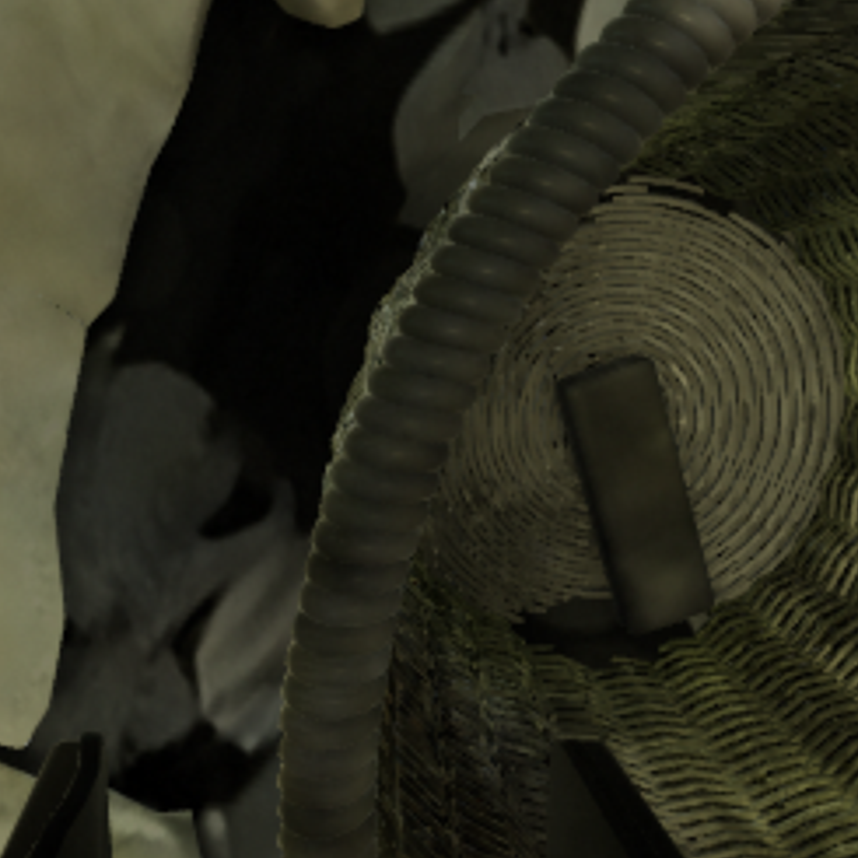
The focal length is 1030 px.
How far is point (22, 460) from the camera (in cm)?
33.8
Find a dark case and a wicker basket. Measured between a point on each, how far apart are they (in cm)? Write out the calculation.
Dark case: pixel (656, 516), depth ~ 38.0 cm
Wicker basket: pixel (418, 751), depth ~ 26.3 cm
Difference across the image ~ 11.4 cm
Depth difference = 38.0 - 26.3 = 11.7 cm
Total distance = sqrt(difference across the image**2 + depth difference**2) = sqrt(11.4**2 + 11.7**2) = 16.3 cm
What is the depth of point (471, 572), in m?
0.397
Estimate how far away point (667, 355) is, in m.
0.390
